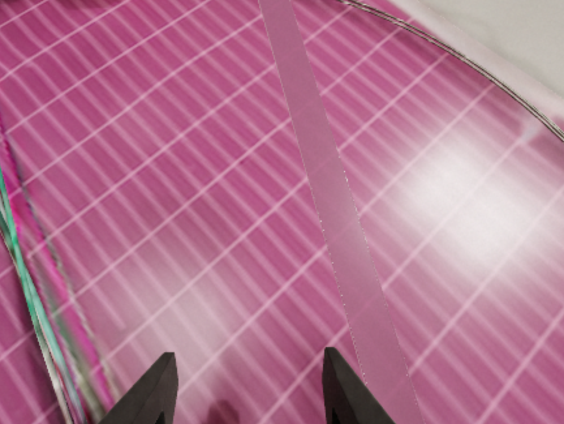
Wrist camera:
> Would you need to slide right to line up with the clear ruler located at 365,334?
yes
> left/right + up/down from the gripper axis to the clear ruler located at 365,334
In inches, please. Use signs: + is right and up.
(1.8, -0.9)
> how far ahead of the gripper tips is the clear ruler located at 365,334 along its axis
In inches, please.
1.4
